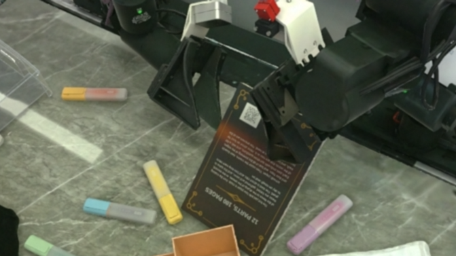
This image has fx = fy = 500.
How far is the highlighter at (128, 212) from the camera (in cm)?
79.2
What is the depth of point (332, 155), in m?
0.789
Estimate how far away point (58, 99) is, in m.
0.908
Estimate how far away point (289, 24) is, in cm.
51.1
